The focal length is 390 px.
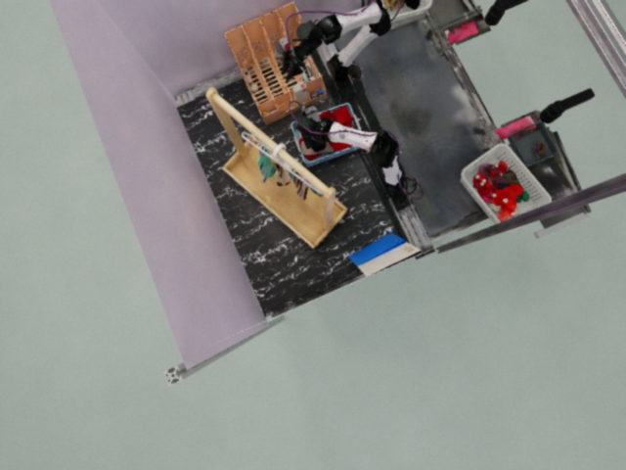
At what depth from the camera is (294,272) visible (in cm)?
176.0

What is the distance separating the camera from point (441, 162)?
1.81 m

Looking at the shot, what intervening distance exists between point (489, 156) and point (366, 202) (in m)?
0.60

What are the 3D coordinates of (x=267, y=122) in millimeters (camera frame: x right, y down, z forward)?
(-217, -535, 1845)

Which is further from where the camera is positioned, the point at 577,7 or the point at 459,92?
the point at 459,92

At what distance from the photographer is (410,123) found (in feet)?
6.03

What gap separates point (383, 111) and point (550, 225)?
36.39 inches

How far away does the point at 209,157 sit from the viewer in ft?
6.09

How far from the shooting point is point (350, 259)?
175.7 centimetres

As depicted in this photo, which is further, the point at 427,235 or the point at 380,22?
the point at 427,235

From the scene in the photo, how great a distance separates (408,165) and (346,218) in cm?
38.4

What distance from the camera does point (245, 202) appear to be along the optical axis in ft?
5.96

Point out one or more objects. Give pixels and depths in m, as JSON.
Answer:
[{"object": "orange plastic organizer", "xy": [236, 41], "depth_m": 1.716}, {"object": "blue plastic basket", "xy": [329, 155], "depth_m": 1.743}, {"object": "white basket", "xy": [468, 170], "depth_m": 1.741}, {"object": "wooden rack", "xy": [313, 217], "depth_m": 1.784}, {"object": "grey tray", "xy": [528, 145], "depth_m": 1.802}]

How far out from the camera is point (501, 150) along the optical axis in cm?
174.2

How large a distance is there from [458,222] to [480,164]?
0.29 meters

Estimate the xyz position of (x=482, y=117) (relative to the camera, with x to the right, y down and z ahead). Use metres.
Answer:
(0.805, -0.555, 1.833)

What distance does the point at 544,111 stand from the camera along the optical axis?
5.837ft

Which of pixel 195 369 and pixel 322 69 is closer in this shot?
pixel 195 369
